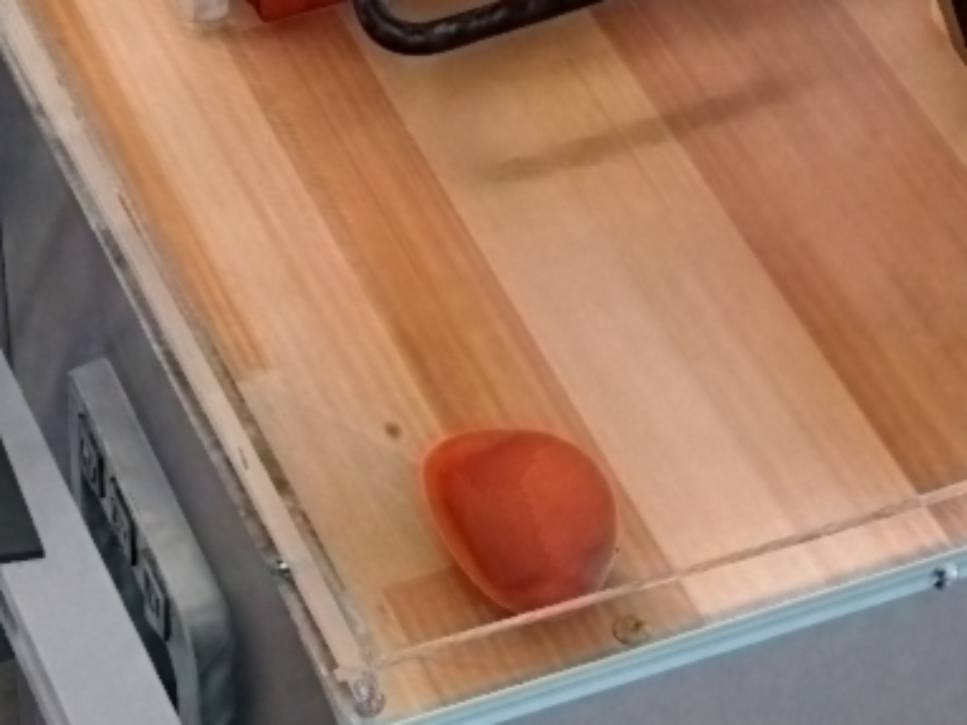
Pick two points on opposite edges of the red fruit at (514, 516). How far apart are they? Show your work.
True size ≈ 3.8 cm
Edge pixels: (444, 538), (610, 488)
Size in pixels = √((610 - 444)² + (538 - 488)²) = 173 px
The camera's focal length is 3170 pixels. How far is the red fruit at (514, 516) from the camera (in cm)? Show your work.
Depth = focal length · true size / size in pixels = 3170 · 3.8 / 173 = 69.6 cm
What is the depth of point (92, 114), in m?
0.798
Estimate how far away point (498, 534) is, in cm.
66.6
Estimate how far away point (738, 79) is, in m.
0.802
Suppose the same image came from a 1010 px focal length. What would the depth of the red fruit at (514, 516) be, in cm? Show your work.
Depth = focal length · true size / size in pixels = 1010 · 3.8 / 173 = 22.2 cm
